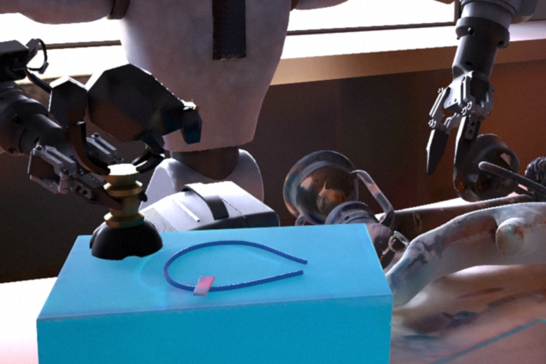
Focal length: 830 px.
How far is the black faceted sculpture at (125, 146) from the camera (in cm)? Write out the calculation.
Actual size ≈ 13.2 cm
Endpoints: (79, 164), (201, 119)
Apparent size = √((201 - 79)² + (164 - 119)²) = 130 px
Distance = focal length · actual size / apparent size = 830 · 13.2 / 130 = 84.3 cm
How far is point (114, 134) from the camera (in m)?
0.855
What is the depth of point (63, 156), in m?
0.901
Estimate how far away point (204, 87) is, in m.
1.388
